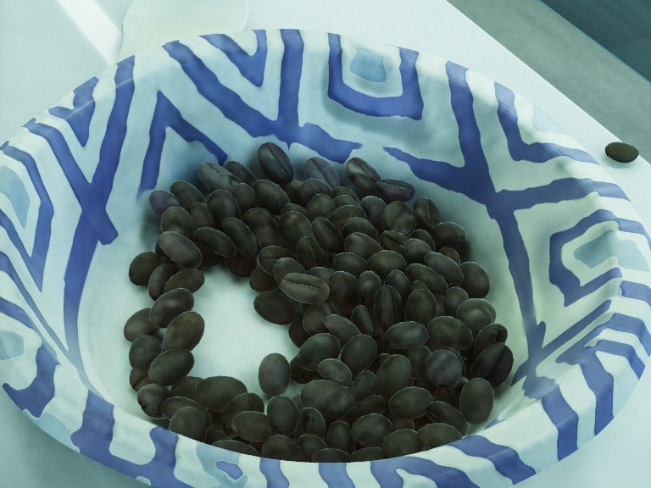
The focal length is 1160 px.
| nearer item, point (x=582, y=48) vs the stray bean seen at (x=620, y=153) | The stray bean seen at (x=620, y=153) |
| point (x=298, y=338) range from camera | 10.7 inches |
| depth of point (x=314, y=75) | 12.0 inches |
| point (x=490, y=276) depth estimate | 11.4 inches |
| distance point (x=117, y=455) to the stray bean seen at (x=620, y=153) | 7.5 inches |
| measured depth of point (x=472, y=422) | 9.9 inches |
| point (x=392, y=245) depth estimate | 11.4 inches |
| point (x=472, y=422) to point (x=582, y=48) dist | 72.8 inches |
